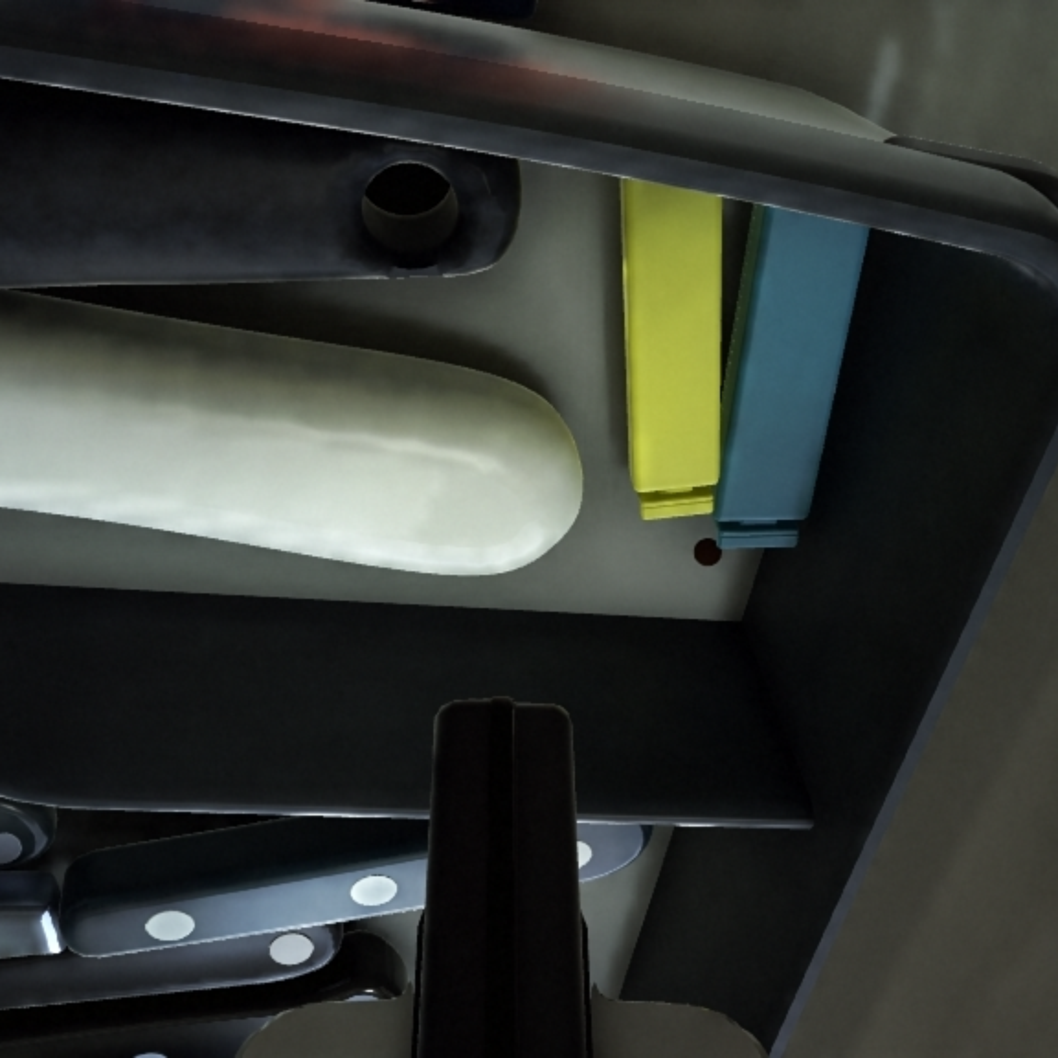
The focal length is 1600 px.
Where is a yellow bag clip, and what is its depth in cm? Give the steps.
Position in the image: (687, 278)
Opposite edges: (624, 348), (719, 345)
Span in pixels = √((719 - 624)² + (348 - 345)²) = 95 px
True span ≈ 1.3 cm
Depth = focal length · true span / span in pixels = 1600 · 1.3 / 95 = 21.9 cm
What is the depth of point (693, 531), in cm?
24.7
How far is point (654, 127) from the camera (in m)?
0.159
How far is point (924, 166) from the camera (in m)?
0.171
